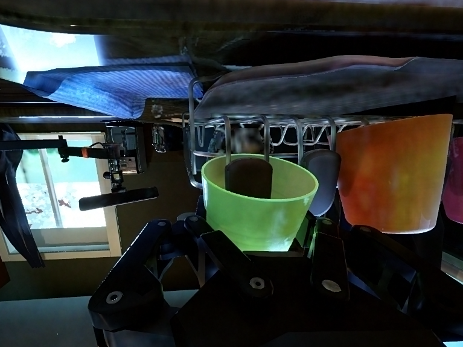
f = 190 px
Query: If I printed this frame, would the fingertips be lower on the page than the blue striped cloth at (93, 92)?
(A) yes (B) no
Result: (A)
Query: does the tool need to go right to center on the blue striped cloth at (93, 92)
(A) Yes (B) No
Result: (B)
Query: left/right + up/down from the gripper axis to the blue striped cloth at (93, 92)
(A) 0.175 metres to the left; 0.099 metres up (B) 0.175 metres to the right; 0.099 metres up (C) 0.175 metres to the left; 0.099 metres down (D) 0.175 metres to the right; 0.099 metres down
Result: (A)
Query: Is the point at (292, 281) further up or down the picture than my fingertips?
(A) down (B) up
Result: (A)
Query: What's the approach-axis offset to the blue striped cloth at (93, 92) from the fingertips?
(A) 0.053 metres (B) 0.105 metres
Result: (B)
